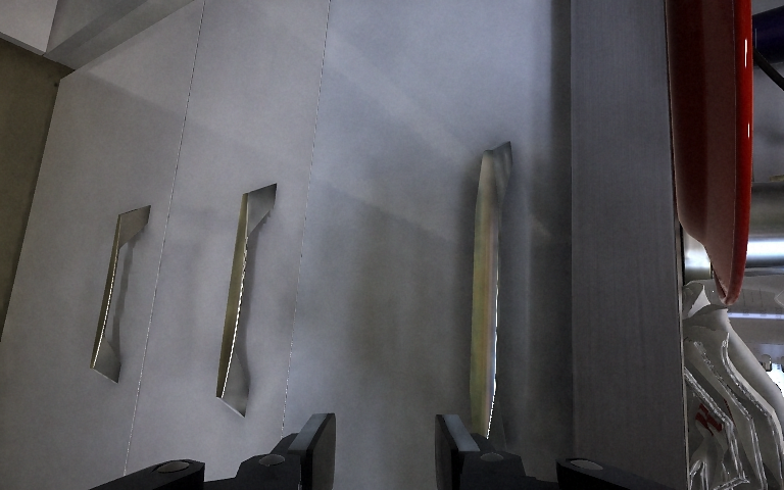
<question>Is the red plate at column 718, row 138 less than 32 centimeters from where the fingers end? Yes or no?</question>
<answer>Yes.</answer>
<question>Is point column 510, row 249 less than 6 centimeters from where the fingers end? Yes or no?</question>
<answer>No.</answer>
<question>Is point column 561, row 454 less than 6 centimeters from where the fingers end? Yes or no?</question>
<answer>No.</answer>
<question>Is point column 127, row 398 less than 80 centimeters from where the fingers end? Yes or no?</question>
<answer>Yes.</answer>
